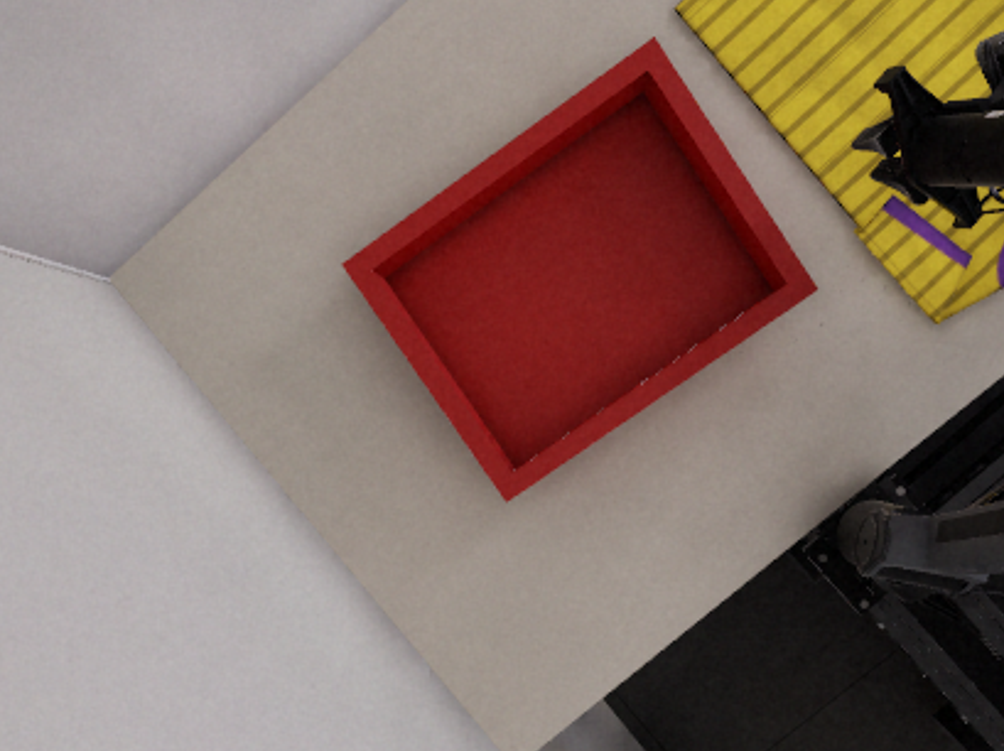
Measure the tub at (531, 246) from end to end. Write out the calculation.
Real size ≈ 37.2 cm
Edge pixels: (422, 380), (736, 163)
Size in the image = √((736 − 422)² + (380 − 163)²) = 382 px
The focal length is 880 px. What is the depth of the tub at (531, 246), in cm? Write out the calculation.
Distance from the camera = focal length × real size ÷ size in the image = 880 × 37.2 ÷ 382 = 85.7 cm
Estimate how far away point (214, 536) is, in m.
0.74
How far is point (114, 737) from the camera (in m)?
0.47
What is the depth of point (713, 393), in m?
0.94
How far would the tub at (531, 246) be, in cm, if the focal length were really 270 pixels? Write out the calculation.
Distance from the camera = focal length × real size ÷ size in the image = 270 × 37.2 ÷ 382 = 26.3 cm
